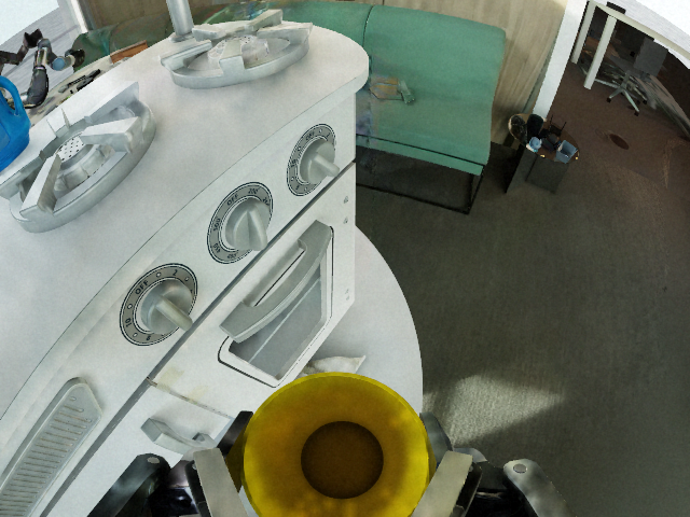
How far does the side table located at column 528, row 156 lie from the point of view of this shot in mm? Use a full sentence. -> The distance between the camera and the side table located at column 528, row 156 comes out to 1636 mm.
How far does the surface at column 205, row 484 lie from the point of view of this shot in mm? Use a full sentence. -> The distance between the camera and the surface at column 205, row 484 comes out to 77 mm.
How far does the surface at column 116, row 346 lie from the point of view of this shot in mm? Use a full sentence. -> The distance between the camera and the surface at column 116, row 346 comes out to 160 mm.
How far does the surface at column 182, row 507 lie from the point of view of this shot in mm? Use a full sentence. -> The distance between the camera and the surface at column 182, row 507 comes out to 86 mm.
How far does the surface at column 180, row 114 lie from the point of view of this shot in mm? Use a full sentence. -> The distance between the camera and the surface at column 180, row 114 comes out to 210 mm.
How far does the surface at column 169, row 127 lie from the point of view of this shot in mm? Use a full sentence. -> The distance between the camera and the surface at column 169, row 127 comes out to 201 mm.
